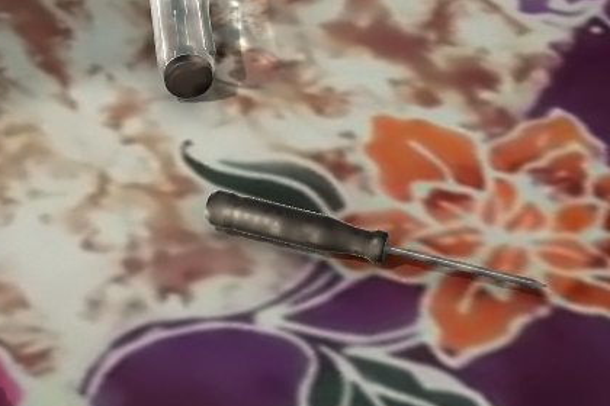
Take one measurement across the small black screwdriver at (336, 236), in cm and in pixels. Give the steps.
Real size ~ 9.4 cm
Edges: (206, 205), (540, 287)
Size in pixels = sqrt((540 - 206)**2 + (287 - 205)**2) = 344 px
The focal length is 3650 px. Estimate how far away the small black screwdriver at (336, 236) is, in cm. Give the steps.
Depth = focal length * real size / size in pixels = 3650 * 9.4 / 344 = 99.7 cm
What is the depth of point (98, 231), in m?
1.01
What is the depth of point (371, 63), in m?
1.06
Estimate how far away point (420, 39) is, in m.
1.07
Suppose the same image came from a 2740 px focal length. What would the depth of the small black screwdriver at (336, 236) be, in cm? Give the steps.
Depth = focal length * real size / size in pixels = 2740 * 9.4 / 344 = 74.9 cm
